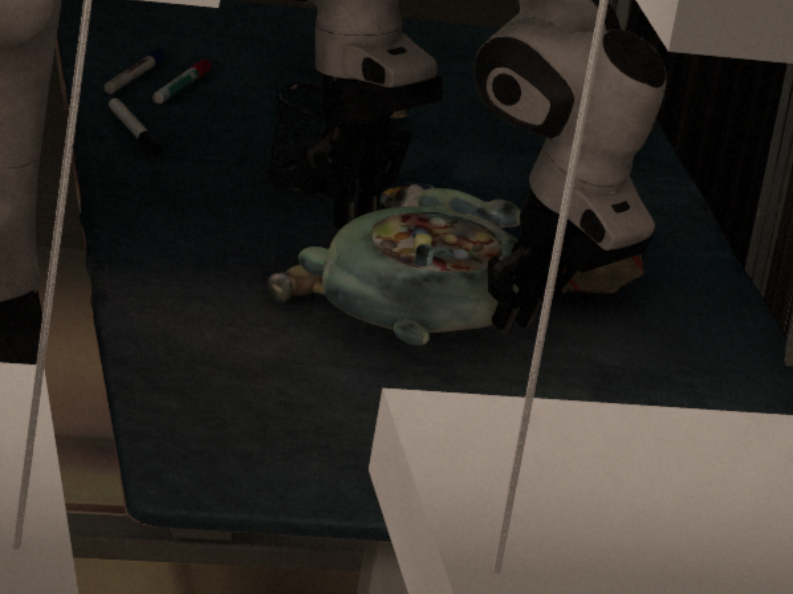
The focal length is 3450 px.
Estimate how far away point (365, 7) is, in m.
3.474
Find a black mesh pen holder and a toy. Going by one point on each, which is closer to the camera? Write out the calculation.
Black mesh pen holder: at (296, 182), depth ~ 385.1 cm
Toy: at (375, 251), depth ~ 346.7 cm
Depths: 346.7 < 385.1
Closer: toy
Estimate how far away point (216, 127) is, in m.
3.967
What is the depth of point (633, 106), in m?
3.258
